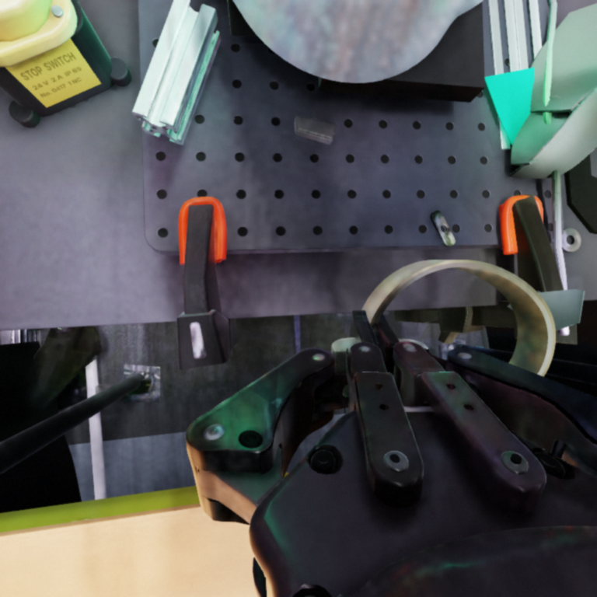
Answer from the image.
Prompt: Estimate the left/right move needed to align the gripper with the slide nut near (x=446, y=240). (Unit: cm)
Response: 7.0 cm to the right

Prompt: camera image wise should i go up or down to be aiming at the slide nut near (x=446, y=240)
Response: up

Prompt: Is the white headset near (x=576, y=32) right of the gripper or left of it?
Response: right

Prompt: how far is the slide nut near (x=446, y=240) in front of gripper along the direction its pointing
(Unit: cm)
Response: 7.7 cm

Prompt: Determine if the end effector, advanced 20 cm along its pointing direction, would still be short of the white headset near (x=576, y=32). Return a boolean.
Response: false

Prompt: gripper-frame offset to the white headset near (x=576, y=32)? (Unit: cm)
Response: 17.1 cm to the right, 17.4 cm up, 14.3 cm forward

